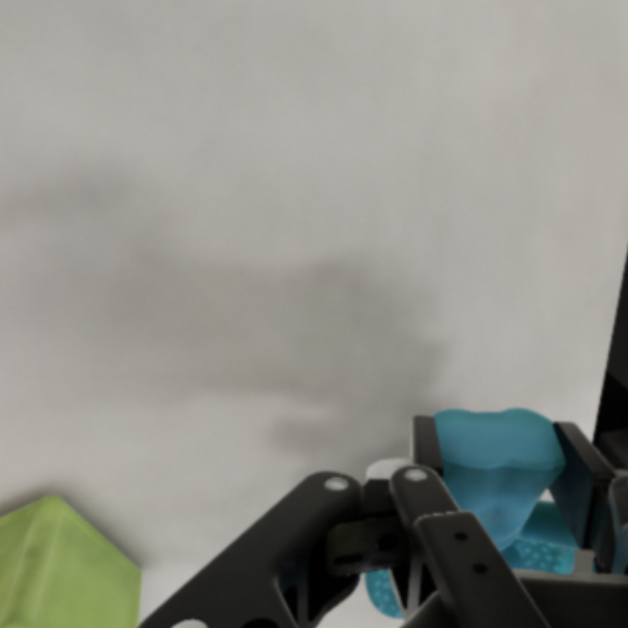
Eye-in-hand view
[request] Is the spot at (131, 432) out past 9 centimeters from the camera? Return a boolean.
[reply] True
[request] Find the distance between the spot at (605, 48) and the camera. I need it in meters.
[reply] 0.160 meters
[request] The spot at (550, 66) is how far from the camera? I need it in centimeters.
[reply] 16.0 centimeters
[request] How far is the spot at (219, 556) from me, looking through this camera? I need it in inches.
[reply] 3.5 inches
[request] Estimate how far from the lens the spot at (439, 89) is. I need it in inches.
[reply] 6.2 inches
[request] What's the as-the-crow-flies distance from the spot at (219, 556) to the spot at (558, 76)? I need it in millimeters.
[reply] 161 millimeters
